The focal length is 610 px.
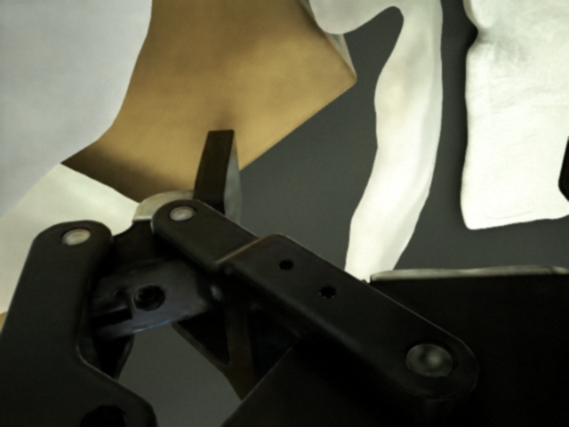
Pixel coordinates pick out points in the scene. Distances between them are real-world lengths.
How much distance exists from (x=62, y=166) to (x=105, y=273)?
6.5 cm

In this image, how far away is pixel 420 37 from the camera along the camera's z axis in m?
0.148

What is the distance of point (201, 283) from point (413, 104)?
7.4 centimetres

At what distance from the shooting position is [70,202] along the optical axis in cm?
16.3

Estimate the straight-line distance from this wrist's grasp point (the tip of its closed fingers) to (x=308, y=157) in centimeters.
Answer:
30.5

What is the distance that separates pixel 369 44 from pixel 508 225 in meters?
0.201

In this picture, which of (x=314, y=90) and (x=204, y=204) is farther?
(x=314, y=90)

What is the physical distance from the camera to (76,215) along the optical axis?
0.539 feet

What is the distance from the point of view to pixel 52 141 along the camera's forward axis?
0.060 m

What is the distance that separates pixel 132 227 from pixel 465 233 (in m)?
0.436

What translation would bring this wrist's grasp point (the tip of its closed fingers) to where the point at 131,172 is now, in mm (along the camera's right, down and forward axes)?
(-75, 10, 8)

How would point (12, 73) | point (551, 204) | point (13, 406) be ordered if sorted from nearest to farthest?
point (12, 73) < point (13, 406) < point (551, 204)

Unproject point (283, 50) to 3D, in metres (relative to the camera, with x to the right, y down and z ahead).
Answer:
(0.000, -0.043, 0.160)

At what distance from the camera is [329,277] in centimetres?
9.0

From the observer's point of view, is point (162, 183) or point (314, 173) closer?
point (162, 183)

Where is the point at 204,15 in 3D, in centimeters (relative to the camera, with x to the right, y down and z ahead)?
(-2.0, -5.0, 15.4)

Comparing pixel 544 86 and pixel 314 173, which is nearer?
pixel 544 86

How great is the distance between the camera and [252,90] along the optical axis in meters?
0.165

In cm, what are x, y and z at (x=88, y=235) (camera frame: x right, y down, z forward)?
(-3.5, 0.4, 10.9)

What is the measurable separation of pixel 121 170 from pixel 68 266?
0.079m

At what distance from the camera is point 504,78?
420 millimetres

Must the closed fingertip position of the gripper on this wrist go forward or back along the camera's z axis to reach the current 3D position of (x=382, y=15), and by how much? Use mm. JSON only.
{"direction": "forward", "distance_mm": 246}

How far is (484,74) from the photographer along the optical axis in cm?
41.9

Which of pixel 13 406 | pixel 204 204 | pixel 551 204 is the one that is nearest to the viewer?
pixel 13 406

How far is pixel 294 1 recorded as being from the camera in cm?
15.4

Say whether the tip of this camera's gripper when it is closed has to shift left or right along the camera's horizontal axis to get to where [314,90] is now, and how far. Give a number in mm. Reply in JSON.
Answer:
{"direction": "left", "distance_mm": 22}

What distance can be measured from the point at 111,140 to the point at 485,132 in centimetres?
33.3
